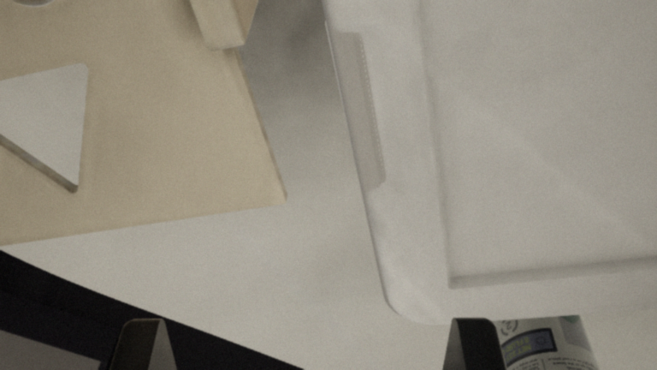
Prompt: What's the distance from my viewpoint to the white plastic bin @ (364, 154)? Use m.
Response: About 0.204 m.

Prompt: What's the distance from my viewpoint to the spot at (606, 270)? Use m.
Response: About 0.231 m.

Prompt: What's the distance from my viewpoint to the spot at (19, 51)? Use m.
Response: About 0.168 m.

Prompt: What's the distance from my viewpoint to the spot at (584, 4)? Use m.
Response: About 0.174 m.

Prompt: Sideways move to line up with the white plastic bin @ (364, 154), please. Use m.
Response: Right 0.014 m.

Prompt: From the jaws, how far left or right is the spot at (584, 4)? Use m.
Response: Right 0.073 m.

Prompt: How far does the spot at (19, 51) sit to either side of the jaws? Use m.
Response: Left 0.079 m.

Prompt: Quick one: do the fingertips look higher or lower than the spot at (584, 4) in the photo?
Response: Lower.

